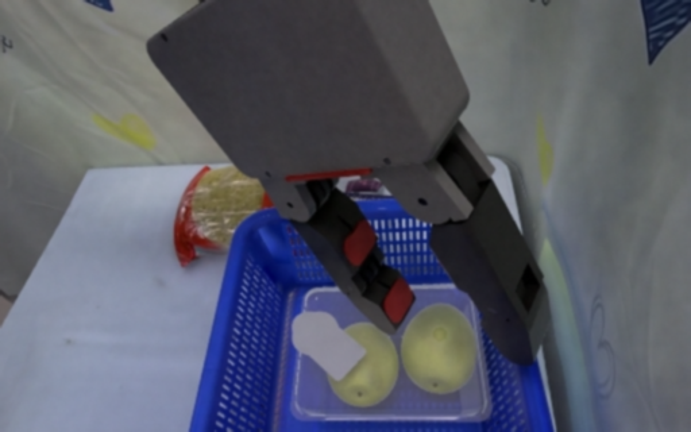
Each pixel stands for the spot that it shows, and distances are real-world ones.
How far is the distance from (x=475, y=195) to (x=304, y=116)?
106mm

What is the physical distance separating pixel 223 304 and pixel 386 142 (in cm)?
26.5

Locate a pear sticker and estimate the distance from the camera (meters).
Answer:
(309, 328), 0.444 meters

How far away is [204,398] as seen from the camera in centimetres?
38.7

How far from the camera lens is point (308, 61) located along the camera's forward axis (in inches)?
9.21

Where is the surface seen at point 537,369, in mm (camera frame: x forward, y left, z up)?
(372, -148, -118)

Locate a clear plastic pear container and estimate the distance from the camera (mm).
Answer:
[409, 361], 419 mm

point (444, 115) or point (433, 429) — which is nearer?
point (444, 115)

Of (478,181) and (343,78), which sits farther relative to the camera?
(478,181)

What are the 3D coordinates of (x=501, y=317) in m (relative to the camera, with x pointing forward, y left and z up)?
(0.310, -0.100, -0.065)

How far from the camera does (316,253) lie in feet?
1.279

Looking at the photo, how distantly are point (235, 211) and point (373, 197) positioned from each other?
0.588 feet

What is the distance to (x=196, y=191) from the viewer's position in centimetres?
63.3

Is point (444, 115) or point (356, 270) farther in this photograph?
point (356, 270)

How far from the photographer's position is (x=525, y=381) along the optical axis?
1.205 feet

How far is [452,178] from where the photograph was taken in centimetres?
26.2

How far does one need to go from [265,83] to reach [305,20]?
0.056 metres

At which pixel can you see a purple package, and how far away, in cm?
(354,186), 66.0 cm

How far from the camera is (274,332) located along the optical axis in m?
0.519

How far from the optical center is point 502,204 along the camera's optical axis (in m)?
0.288
